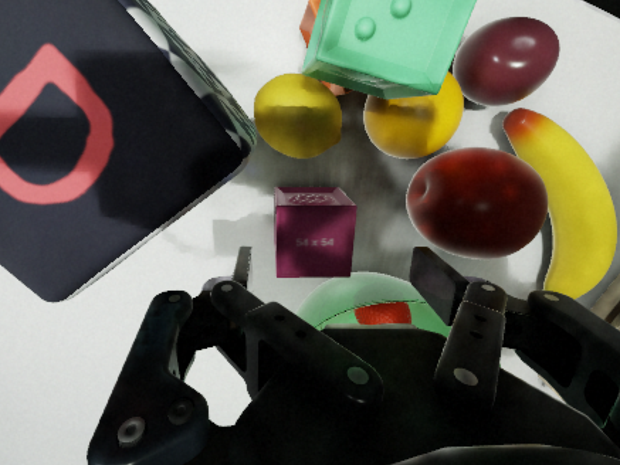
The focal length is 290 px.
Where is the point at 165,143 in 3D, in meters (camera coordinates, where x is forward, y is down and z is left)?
(0.068, -0.023, 0.038)

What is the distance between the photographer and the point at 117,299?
25.7 cm

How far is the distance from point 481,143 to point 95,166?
267mm

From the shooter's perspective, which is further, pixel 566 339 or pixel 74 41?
pixel 566 339

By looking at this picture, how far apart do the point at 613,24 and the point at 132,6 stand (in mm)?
319

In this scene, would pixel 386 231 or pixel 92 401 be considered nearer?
pixel 386 231

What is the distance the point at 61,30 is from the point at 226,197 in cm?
18.1

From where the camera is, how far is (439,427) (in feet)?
0.244

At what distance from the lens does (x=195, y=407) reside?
0.067 m

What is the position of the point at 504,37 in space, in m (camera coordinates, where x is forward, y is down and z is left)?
(0.181, -0.117, -0.110)

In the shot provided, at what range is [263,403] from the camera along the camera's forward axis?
0.241 feet

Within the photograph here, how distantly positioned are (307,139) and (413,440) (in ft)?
0.490

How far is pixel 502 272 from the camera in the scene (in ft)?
0.990

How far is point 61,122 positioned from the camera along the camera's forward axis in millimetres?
63

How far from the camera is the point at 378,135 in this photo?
0.653ft

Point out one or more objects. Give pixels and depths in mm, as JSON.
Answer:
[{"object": "red apple", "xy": [471, 186], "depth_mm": 190}, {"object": "pink block", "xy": [329, 227], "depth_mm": 202}, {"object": "green cube", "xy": [399, 50], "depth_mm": 118}, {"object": "yellow banana", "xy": [585, 216], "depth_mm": 249}, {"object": "yellow lemon", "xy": [305, 121], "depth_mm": 170}, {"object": "dark purple plum", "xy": [493, 54], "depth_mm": 183}]

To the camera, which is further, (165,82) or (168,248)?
(168,248)

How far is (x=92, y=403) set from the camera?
300 millimetres
